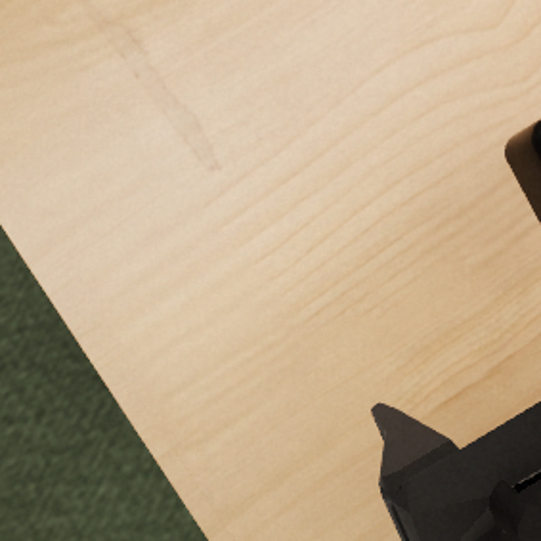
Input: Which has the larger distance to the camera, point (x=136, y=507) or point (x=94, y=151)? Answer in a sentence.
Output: Out of point (x=136, y=507) and point (x=94, y=151), the one further from the camera is point (x=136, y=507).
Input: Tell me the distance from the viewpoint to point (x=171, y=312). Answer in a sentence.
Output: Point (x=171, y=312) is at a depth of 50.3 centimetres.
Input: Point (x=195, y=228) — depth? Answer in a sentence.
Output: The distance from the camera to point (x=195, y=228) is 51.0 centimetres.
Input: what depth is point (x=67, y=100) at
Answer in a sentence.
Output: The camera sees point (x=67, y=100) at a depth of 53.5 centimetres.
